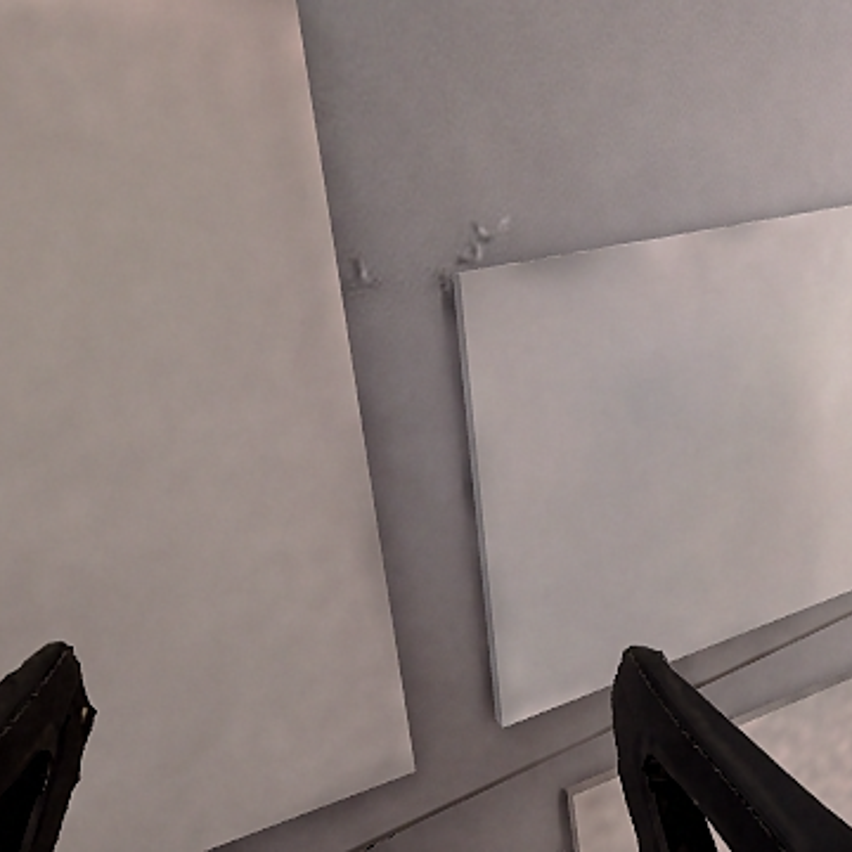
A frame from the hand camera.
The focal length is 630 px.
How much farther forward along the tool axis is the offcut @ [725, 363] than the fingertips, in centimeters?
The offcut @ [725, 363]: 11.6 cm.

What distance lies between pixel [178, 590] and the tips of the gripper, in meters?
approx 0.072 m

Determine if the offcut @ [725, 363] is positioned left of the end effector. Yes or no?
No.

